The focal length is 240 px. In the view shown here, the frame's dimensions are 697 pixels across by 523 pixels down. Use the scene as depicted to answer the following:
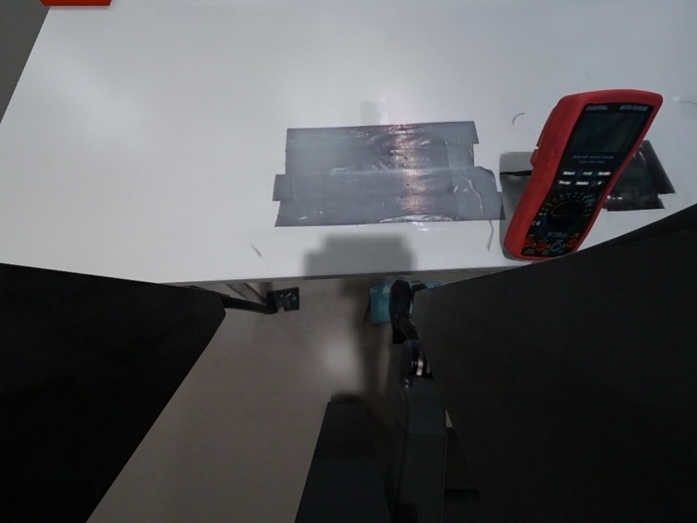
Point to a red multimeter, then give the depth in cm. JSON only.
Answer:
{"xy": [597, 122], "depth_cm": 22.8}

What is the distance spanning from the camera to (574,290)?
0.029 meters

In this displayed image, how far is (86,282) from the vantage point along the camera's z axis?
0.151 ft

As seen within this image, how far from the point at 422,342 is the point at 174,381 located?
0.249ft

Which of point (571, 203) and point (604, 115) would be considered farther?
point (571, 203)

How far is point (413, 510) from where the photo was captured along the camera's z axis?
0.430m

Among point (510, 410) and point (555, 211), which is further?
point (555, 211)

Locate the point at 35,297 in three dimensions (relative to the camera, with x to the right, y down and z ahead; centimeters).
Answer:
(-5.0, 0.6, 3.9)

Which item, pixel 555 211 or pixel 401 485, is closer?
pixel 555 211

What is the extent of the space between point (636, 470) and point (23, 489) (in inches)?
3.22

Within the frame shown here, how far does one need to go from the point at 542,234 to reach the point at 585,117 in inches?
4.71

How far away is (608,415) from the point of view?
2.6cm

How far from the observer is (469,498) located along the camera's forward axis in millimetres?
539

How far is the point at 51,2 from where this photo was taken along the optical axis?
1.518 feet

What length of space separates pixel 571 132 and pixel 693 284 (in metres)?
0.310

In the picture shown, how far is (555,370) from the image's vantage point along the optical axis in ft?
0.105

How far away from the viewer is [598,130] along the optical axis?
0.231m

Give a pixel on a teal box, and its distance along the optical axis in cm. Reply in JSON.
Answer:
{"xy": [381, 298], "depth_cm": 103.0}

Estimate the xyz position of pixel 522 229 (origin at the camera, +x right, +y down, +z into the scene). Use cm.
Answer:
(20.6, -3.7, 28.8)
